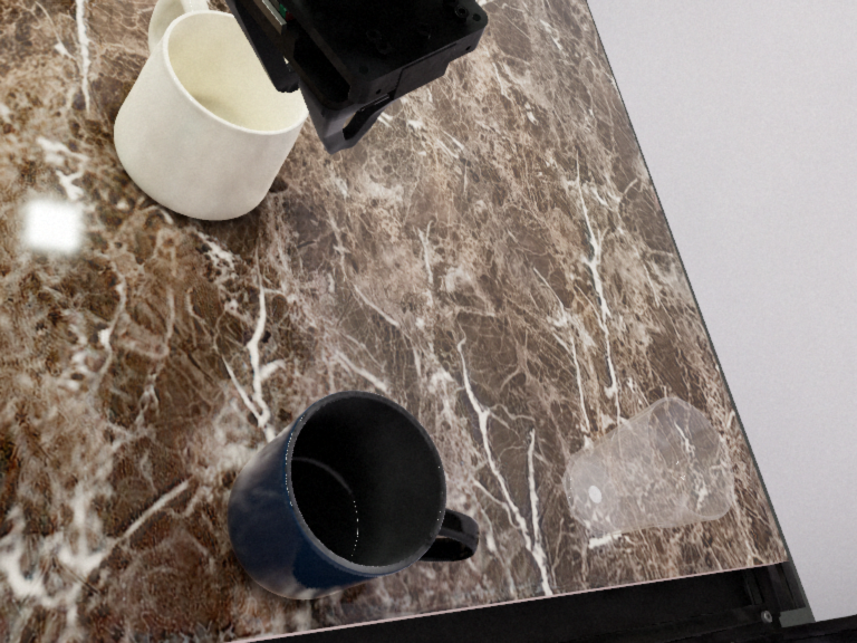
[INFO] nearer item, the clear drinking glass at x=645, y=479 vs the dark blue mug at x=315, y=533: The dark blue mug.
[INFO] length (the clear drinking glass at x=645, y=479): 0.116 meters.
[INFO] the dark blue mug at x=315, y=533 width: 0.113 meters.
[INFO] the clear drinking glass at x=645, y=479 breadth: 0.074 meters.
